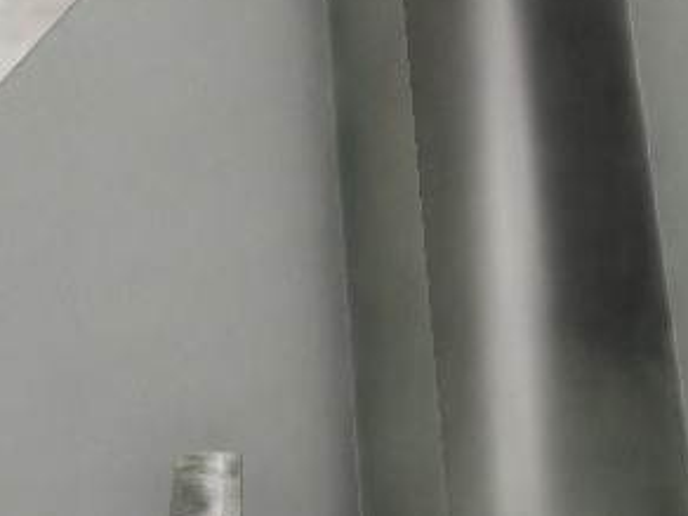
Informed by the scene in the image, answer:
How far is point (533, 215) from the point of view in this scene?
0.170m

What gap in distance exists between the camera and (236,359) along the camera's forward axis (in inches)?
7.77

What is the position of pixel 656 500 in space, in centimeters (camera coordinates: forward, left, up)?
(16.2, -3.3, -2.6)

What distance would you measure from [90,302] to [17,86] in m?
0.034

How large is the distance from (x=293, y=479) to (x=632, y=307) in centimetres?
5.0

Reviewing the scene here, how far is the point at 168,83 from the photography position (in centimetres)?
21.2

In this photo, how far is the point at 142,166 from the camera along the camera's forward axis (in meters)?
0.206

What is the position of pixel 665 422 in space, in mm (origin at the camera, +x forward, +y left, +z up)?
(167, -35, -18)

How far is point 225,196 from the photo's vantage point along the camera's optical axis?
8.14 inches

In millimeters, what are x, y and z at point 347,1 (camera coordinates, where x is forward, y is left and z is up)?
(192, 0, 32)

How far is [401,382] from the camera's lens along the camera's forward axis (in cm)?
16.9

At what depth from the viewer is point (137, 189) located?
0.670ft

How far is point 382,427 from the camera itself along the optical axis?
0.170 metres

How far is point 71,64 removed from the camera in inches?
8.25
